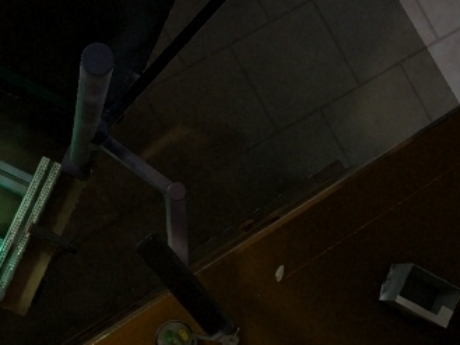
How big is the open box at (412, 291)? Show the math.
True size ≈ 12.3 cm
Opposite edges: (385, 277), (452, 311)
Size in pixels = √((452 − 385)² + (311 − 277)²) = 75 px
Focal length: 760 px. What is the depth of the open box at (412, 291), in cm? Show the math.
Distance = focal length × true size ÷ size in pixels = 760 × 12.3 ÷ 75 = 124.6 cm
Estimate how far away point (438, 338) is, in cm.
135.6
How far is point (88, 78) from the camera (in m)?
0.756
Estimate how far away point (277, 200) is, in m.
2.143
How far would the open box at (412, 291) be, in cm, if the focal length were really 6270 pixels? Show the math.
Distance = focal length × true size ÷ size in pixels = 6270 × 12.3 ÷ 75 = 1028.3 cm
